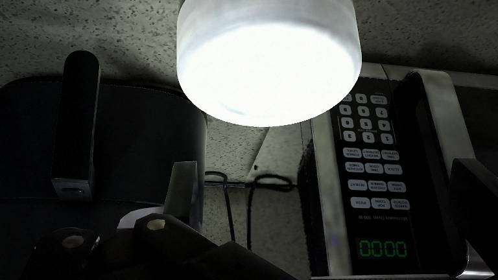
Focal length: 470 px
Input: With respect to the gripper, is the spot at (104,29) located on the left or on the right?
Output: left
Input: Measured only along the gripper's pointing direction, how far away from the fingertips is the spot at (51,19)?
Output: 33.0 cm
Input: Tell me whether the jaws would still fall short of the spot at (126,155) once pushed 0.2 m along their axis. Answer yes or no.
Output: yes
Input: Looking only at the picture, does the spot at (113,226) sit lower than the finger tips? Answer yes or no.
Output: yes
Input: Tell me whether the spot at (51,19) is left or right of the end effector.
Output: left
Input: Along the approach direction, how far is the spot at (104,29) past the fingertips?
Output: 34.0 cm
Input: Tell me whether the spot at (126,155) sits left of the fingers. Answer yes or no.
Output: yes
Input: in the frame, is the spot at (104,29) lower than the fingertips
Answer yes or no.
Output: no
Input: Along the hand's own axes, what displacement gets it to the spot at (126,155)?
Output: 14.1 cm to the left, 12.3 cm down and 30.2 cm forward
